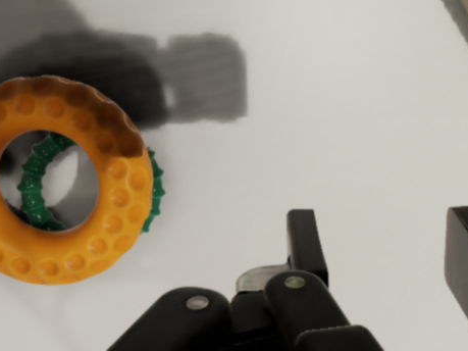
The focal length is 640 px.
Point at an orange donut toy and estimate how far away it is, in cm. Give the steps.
Location: (57, 259)
Edge pixels: (45, 75), (45, 284)
Size in the image = 284 - 75 = 209 px
Actual size ≈ 8.5 cm
Depth = focal length · actual size / size in the image = 640 · 8.5 / 209 = 26.0 cm
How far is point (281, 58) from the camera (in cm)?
28.8
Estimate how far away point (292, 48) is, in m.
0.29
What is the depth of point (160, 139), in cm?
28.9
